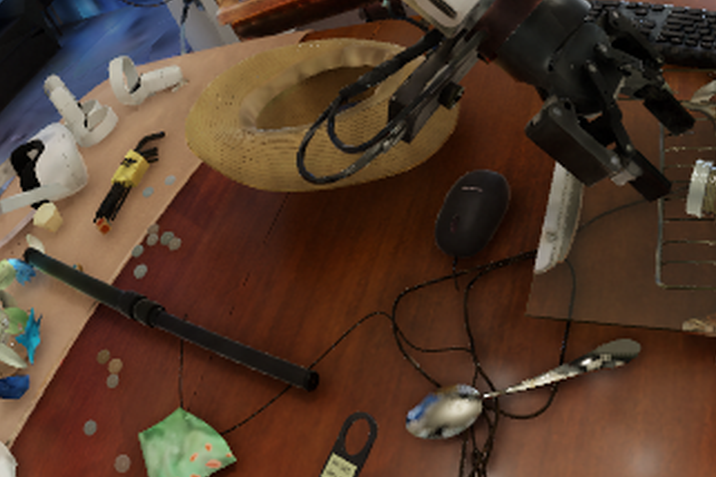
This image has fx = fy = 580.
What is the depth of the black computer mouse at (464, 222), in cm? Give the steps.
Real size ≈ 5.5 cm
Opposite edges: (441, 209), (490, 238)
Size in pixels = √((490 - 441)² + (238 - 209)²) = 57 px
Depth = focal length × real size / size in pixels = 580 × 5.5 / 57 = 56.0 cm
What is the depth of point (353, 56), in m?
0.688
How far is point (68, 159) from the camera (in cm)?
81.1
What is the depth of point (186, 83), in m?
1.008
